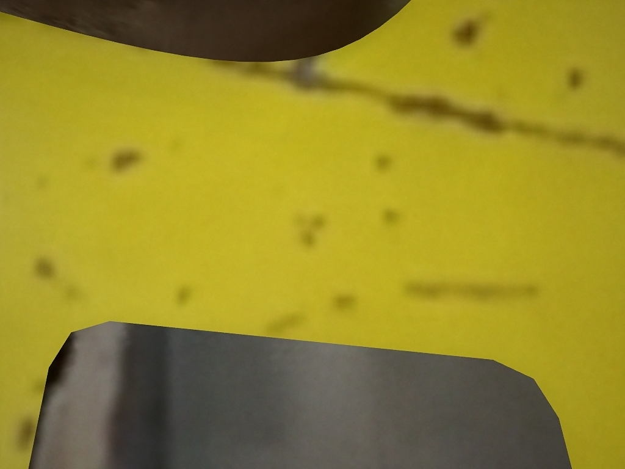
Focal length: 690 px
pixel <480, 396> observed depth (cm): 7.8
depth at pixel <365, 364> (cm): 7.9
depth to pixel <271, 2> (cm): 11.6
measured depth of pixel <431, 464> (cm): 7.6
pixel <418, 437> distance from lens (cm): 7.7
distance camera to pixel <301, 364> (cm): 7.9
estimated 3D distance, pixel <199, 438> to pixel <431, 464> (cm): 2.6
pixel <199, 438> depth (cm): 7.7
